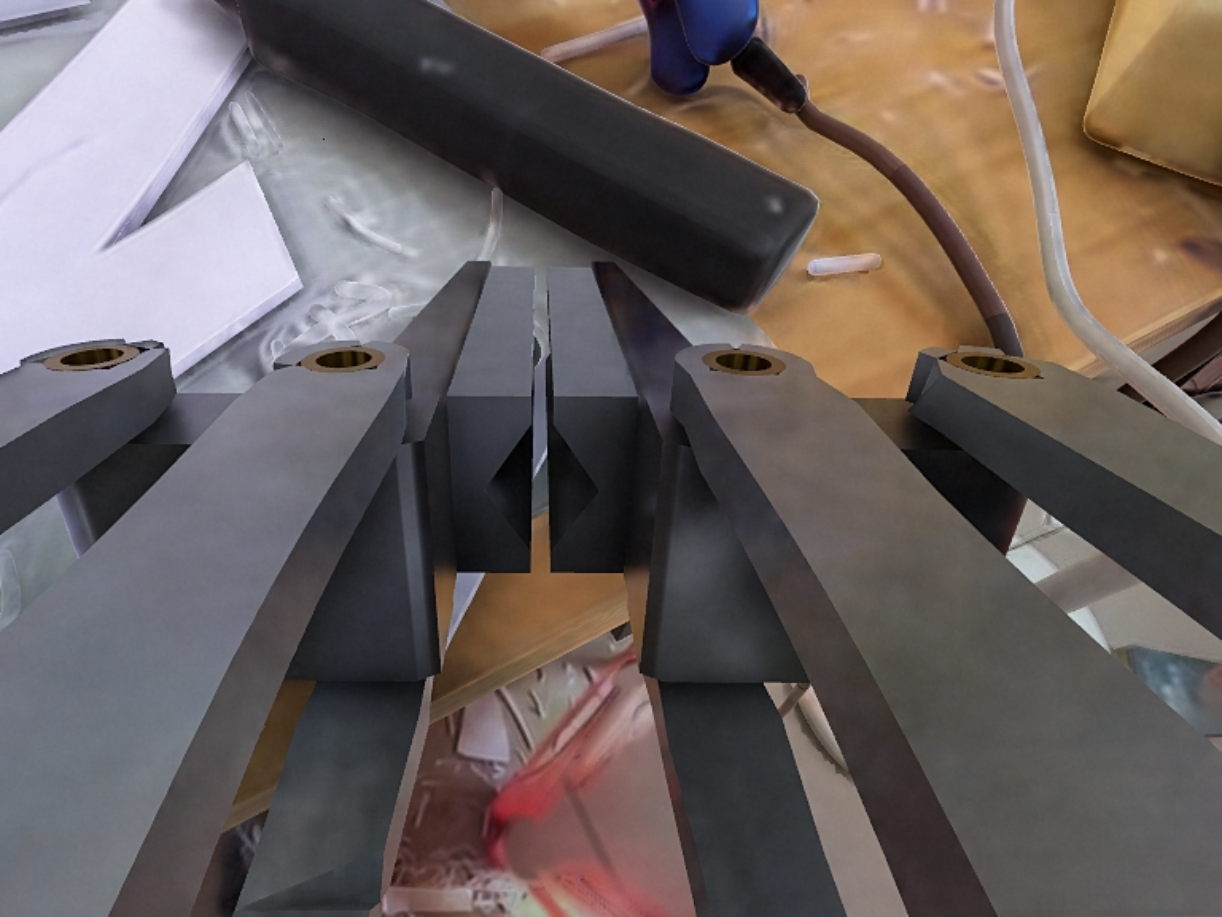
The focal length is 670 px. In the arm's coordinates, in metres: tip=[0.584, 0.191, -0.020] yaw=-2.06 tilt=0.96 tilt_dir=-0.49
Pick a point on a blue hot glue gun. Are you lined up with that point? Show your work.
Blue hot glue gun: at (691, 34)
Where the gripper would land if lowered straight down: (539, 360)
Error right in the picture ≈ 0.034 m
Error up in the picture ≈ 0.083 m
Picture right, in the arm's axes = (cos(yaw), sin(yaw)) = (cos(-2.06), sin(-2.06)) = (-0.470, -0.883)
Picture up, in the arm's axes = (-sin(yaw), cos(yaw)) = (0.883, -0.470)
Move = error right · picture right + error up · picture up = 0.034 · (-0.470, -0.883) + 0.083 · (0.883, -0.470) = (0.057, -0.069) m
New position = tip + move = (0.584, 0.191) + (0.057, -0.069) = (0.641, 0.122) m
Length of the move = √(0.057² + (-0.069)²) = 0.089 m
Lined up (within 0.02 m)? 0.089 ≥ 0.02, so no
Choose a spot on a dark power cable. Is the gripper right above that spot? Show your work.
Dark power cable: at (818, 121)
Where the gripper would land if lowered straight down: (539, 360)
Error right in the picture ≈ 0.063 m
Error up in the picture ≈ 0.064 m
Picture right, in the arm's axes = (cos(yaw), sin(yaw)) = (cos(-2.06), sin(-2.06)) = (-0.470, -0.883)
Picture up, in the arm's axes = (-sin(yaw), cos(yaw)) = (0.883, -0.470)
Move = error right · picture right + error up · picture up = 0.063 · (-0.470, -0.883) + 0.064 · (0.883, -0.470) = (0.027, -0.086) m
New position = tip + move = (0.584, 0.191) + (0.027, -0.086) = (0.611, 0.105) m
Length of the move = √(0.027² + (-0.086)²) = 0.090 m
Lined up (within 0.02 m)? 0.090 ≥ 0.02, so no
